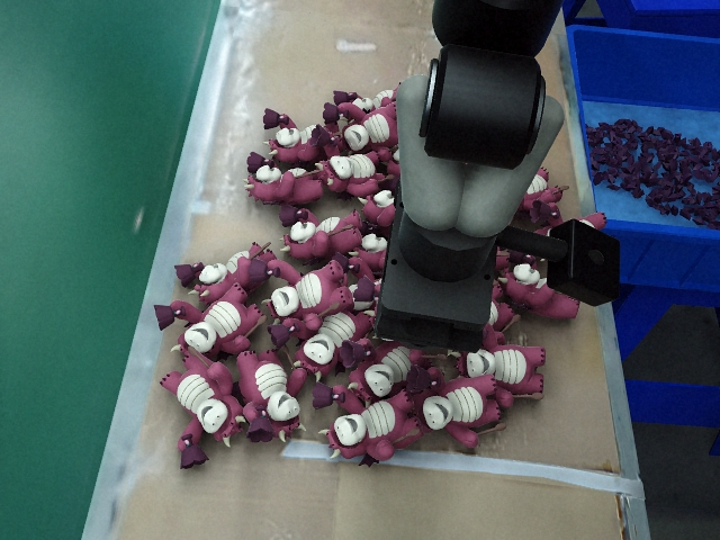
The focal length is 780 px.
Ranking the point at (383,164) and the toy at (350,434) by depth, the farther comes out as the point at (383,164).
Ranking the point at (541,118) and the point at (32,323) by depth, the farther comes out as the point at (32,323).
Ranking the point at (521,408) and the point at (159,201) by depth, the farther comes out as the point at (159,201).
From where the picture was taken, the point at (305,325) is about 0.670m away.
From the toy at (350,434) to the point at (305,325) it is 0.109m.
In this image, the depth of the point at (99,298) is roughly 0.712m.
